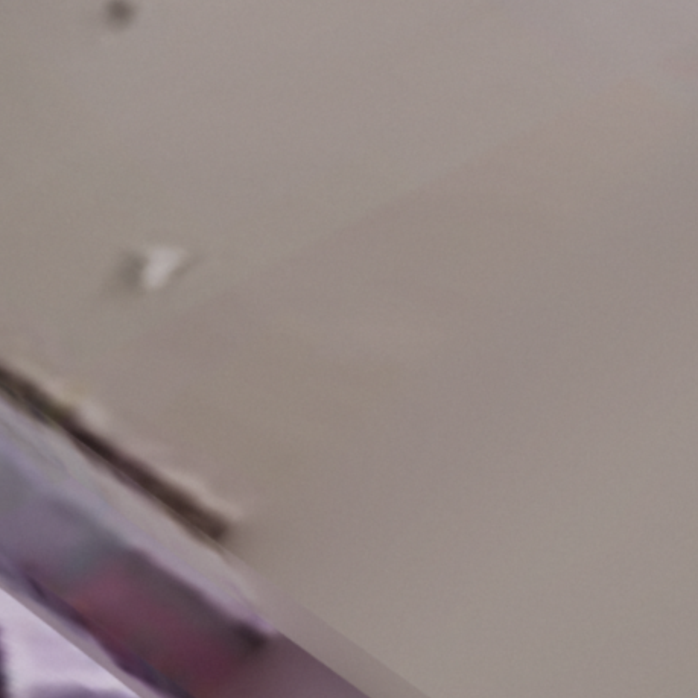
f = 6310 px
(1) Estimate the camera's range to the spot at pixel (119, 260).
[a] 1.31m
[b] 0.27m
[c] 0.46m
[d] 0.77m
Solution: a
(2) Estimate the camera's range to the spot at pixel (631, 15).
[a] 1.35m
[b] 0.45m
[c] 0.78m
[d] 0.26m
Solution: a
(3) Estimate the camera's range to the beige polygonal cutout near (622, 291).
[a] 4.00m
[b] 2.75m
[c] 1.89m
[d] 1.30m
Solution: d
(4) Estimate the camera's range to the spot at pixel (320, 376).
[a] 0.66m
[b] 1.28m
Solution: b
(5) Estimate the camera's range to the spot at pixel (359, 303).
[a] 2.15m
[b] 1.30m
Solution: b
(6) Estimate the camera's range to the spot at pixel (595, 79).
[a] 1.33m
[b] 2.38m
Solution: a
(7) Tell me how far into the scene the spot at pixel (247, 69) sits, measured from the camera.
[a] 0.24m
[b] 0.42m
[c] 1.34m
[d] 0.75m
Solution: c
